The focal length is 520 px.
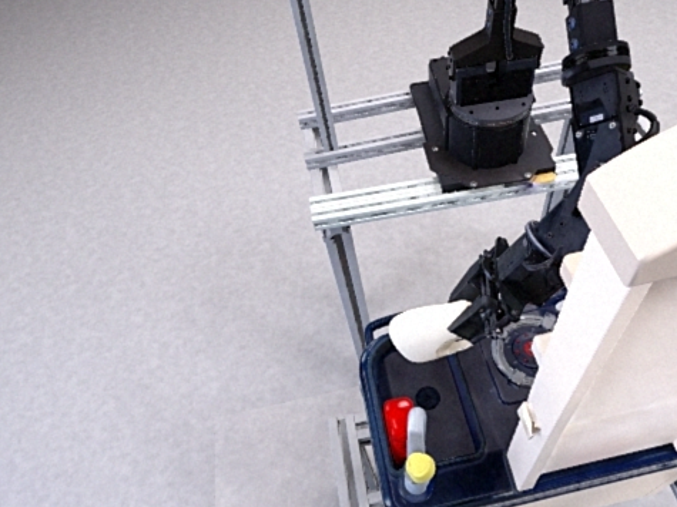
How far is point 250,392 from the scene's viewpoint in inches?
43.46

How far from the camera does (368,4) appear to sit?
6.694 ft

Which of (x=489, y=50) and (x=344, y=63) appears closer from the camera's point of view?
(x=489, y=50)

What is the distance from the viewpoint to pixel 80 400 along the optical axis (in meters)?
1.16

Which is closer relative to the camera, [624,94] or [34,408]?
[624,94]

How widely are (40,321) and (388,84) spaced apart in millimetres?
1196

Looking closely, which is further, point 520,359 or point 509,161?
point 509,161

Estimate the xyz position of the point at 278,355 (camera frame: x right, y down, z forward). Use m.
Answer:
(-0.128, 0.227, 1.148)

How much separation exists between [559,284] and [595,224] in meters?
0.21

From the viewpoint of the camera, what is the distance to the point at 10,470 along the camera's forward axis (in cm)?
108.5

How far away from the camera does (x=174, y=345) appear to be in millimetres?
1209

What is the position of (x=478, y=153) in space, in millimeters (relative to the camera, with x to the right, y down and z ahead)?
(169, -120, 614)

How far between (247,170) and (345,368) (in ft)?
2.34

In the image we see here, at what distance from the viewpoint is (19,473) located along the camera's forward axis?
42.44 inches

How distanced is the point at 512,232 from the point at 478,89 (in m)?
0.74

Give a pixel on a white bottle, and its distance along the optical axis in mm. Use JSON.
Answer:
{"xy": [412, 341], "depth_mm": 455}

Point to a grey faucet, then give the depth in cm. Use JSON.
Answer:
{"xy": [416, 460], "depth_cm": 39.6}

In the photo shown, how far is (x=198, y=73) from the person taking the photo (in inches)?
74.85

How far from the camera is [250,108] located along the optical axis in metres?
1.73
